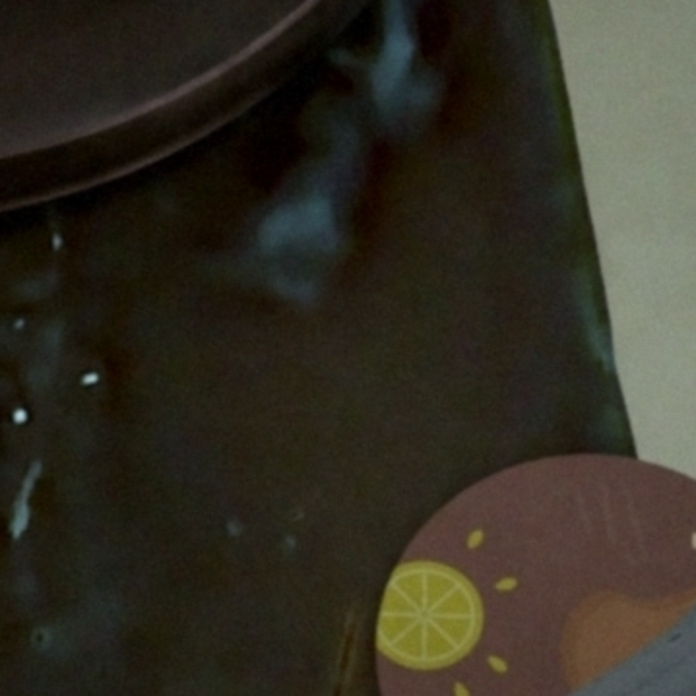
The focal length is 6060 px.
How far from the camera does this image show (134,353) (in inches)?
88.25

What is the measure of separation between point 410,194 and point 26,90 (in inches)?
5.88

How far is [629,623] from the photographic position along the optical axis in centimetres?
219.7

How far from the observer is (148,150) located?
2239 millimetres

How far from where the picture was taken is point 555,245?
2.27 meters

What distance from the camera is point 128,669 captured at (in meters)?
2.19

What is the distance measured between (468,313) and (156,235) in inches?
4.74

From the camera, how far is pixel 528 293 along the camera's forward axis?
7.408 feet

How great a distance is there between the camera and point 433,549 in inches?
86.88

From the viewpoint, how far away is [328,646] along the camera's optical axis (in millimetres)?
2192

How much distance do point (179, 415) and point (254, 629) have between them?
90 millimetres

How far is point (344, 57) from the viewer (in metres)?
2.30

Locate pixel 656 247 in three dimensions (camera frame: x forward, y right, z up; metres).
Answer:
(3.066, 0.156, 0.051)

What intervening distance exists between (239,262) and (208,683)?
0.560 ft

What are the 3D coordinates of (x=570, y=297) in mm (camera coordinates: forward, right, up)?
(2258, 83, 19)

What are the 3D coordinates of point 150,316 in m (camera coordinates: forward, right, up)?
(2.249, -0.073, 0.011)
